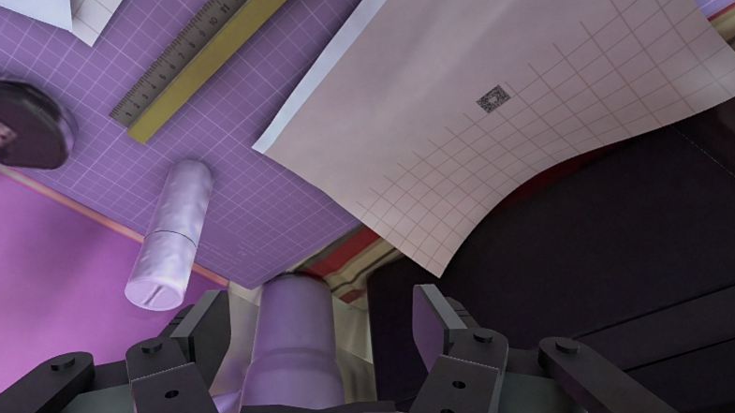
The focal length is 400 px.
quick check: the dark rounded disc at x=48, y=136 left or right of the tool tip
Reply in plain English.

Left, as far as I can tell.

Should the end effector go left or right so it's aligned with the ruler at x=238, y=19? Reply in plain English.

My answer: left.

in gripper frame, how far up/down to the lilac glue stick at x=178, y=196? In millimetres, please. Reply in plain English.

For the arm to point straight at the lilac glue stick at x=178, y=196, its up/down shift in the gripper's frame is 25 millimeters up.

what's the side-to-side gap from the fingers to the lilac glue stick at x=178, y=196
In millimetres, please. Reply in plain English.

Around 97 millimeters to the left.

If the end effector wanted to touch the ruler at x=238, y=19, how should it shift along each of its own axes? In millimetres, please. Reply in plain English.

In the end effector's own frame, reaching the ruler at x=238, y=19 takes a move of 45 millimeters to the left, 127 millimeters up and 94 millimeters forward.

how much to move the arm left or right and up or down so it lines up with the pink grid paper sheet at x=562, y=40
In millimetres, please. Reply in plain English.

Slide 138 millimeters to the right and 118 millimeters up.

